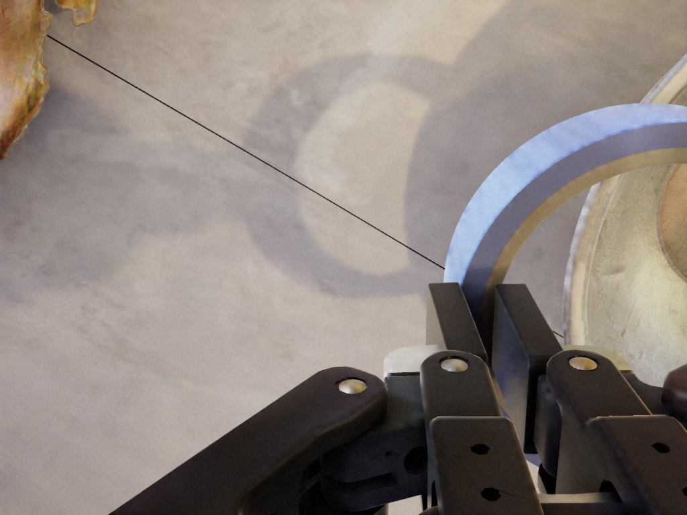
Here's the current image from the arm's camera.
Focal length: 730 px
Measured from the camera, the closer of the point at (56, 334) and the point at (502, 5) is the point at (502, 5).
The direct distance between the point at (56, 334) and the point at (12, 453) works out to 6.9 centimetres.
The camera sees the point at (558, 72) at a depth of 27.5 centimetres.
Of the point at (12, 453) and the point at (647, 10), nearest the camera position is the point at (647, 10).
The point at (342, 439) sits 11.2 centimetres from the camera.
The point at (307, 265) sits 30.5 centimetres from the camera.
The point at (647, 10) lies at a distance from the point at (558, 72) of about 3.7 centimetres.
